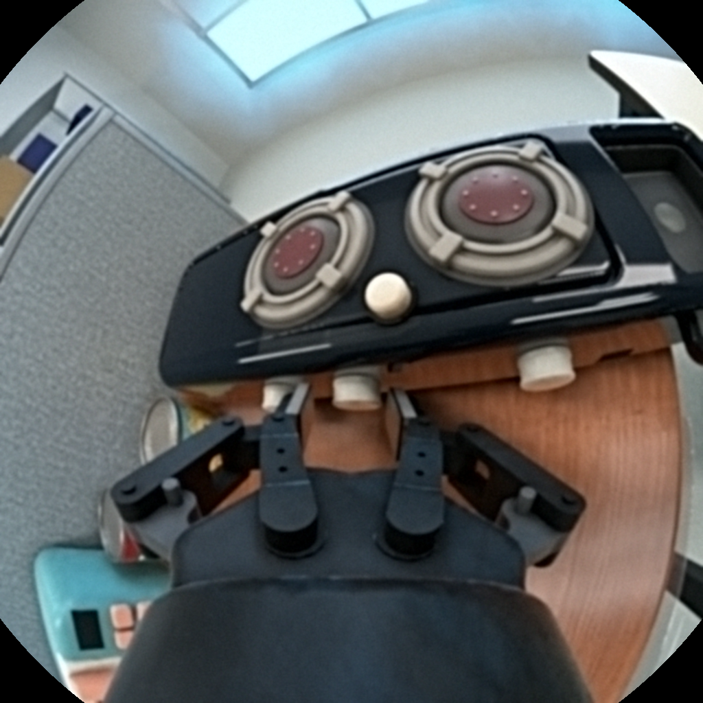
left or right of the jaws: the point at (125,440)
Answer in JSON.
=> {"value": "left"}
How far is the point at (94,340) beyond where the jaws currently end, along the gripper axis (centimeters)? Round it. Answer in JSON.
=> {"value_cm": 7}
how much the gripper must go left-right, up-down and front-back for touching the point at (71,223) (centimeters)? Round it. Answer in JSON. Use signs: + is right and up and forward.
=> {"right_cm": -27, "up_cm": 14, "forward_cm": 7}
